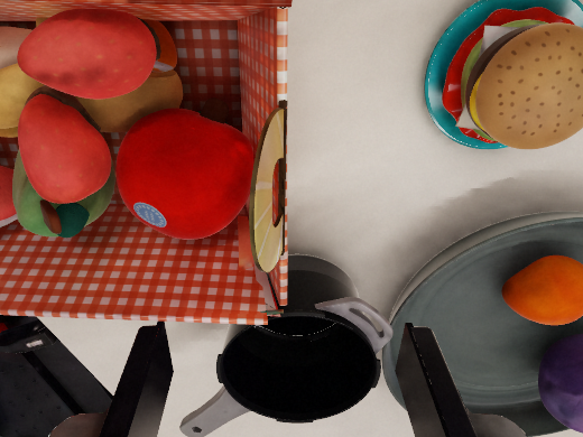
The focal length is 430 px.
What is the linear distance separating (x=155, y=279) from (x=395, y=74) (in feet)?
0.669

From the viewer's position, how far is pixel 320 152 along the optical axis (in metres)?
0.308

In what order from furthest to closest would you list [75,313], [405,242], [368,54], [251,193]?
[405,242] > [368,54] > [75,313] > [251,193]

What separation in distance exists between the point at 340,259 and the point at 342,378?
0.317 feet

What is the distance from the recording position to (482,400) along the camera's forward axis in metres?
0.436

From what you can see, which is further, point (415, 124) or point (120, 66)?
point (415, 124)

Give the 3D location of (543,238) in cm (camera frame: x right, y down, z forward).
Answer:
(19.3, 1.5, 33.7)

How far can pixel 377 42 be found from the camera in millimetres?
271

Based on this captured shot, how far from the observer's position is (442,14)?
0.263m

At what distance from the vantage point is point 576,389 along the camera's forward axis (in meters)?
0.345

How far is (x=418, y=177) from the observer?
319 millimetres

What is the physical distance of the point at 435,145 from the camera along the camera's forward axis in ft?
1.005

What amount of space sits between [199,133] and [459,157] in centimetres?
18.7

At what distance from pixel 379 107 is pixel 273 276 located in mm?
135

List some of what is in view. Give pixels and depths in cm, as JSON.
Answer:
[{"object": "pink red plush toy", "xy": [73, 66], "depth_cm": 17.9}, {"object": "toy burger tomato", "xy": [456, 108], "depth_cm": 27.1}, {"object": "toy burger top bun", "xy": [549, 77], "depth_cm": 21.7}, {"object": "orange plush toy", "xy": [560, 304], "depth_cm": 31.2}]

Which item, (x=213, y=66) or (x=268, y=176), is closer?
(x=268, y=176)

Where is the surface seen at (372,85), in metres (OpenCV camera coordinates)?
(0.053, -0.088, 0.285)

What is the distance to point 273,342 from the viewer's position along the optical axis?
1.294 ft
